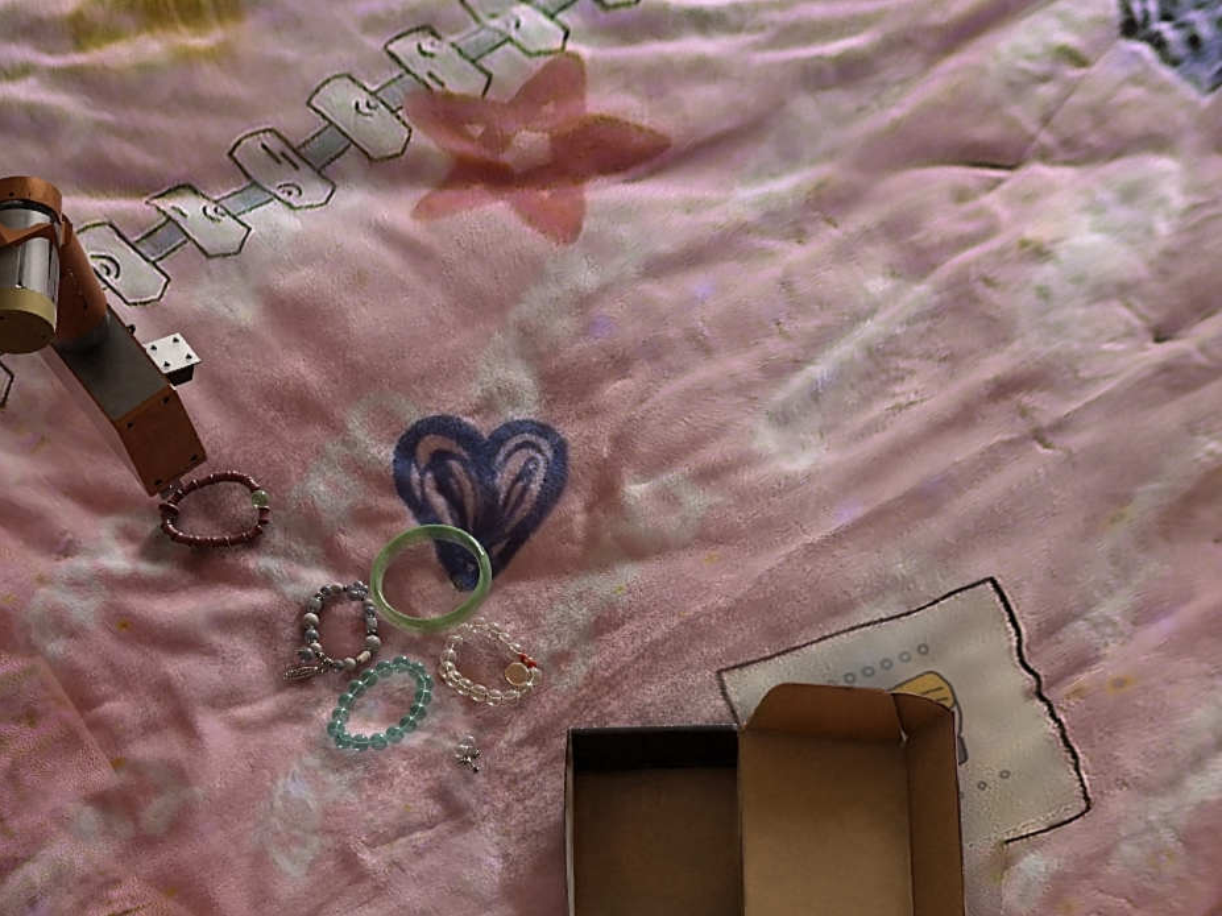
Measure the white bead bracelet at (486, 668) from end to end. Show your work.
Actual span ≈ 4.7 cm
Opposite edges: (463, 694), (512, 641)
Span in the image = √((512 - 463)² + (694 - 641)²) = 72 px
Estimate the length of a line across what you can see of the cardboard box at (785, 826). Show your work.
Actual span ≈ 24.0 cm
Opposite edges: (564, 839), (960, 817)
Span in the image = √((960 - 564)² + (839 - 817)²) = 397 px
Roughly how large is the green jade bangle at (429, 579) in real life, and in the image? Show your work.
Actual span ≈ 7.6 cm
Opposite edges: (370, 579), (491, 579)
Span in the image = 491 - 370 = 121 px
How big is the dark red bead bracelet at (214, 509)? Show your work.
Actual span ≈ 7.0 cm
Opposite edges: (159, 516), (267, 504)
Span in the image = √((267 - 159)² + (516 - 504)²) = 109 px
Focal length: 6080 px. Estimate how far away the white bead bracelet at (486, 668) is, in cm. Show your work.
Distance from the camera = focal length · actual span / span in the image = 6080 · 4.7 / 72 = 396.9 cm
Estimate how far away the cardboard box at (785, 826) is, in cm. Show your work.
Distance from the camera = focal length · actual span / span in the image = 6080 · 24.0 / 397 = 367.6 cm
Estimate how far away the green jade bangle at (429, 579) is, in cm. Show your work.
Distance from the camera = focal length · actual span / span in the image = 6080 · 7.6 / 121 = 381.9 cm
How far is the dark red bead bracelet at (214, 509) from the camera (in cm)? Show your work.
Distance from the camera = focal length · actual span / span in the image = 6080 · 7.0 / 109 = 390.5 cm
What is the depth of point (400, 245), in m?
3.947
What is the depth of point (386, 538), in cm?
382.5
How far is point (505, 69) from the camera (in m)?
4.013
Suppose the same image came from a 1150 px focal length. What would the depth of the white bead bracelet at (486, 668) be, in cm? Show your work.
Distance from the camera = focal length · actual span / span in the image = 1150 · 4.7 / 72 = 75.1 cm
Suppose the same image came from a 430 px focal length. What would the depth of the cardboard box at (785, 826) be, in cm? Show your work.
Distance from the camera = focal length · actual span / span in the image = 430 · 24.0 / 397 = 26.0 cm
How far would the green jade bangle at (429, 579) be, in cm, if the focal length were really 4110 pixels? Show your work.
Distance from the camera = focal length · actual span / span in the image = 4110 · 7.6 / 121 = 258.1 cm
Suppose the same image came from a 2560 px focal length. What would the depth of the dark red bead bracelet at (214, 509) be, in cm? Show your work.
Distance from the camera = focal length · actual span / span in the image = 2560 · 7.0 / 109 = 164.4 cm
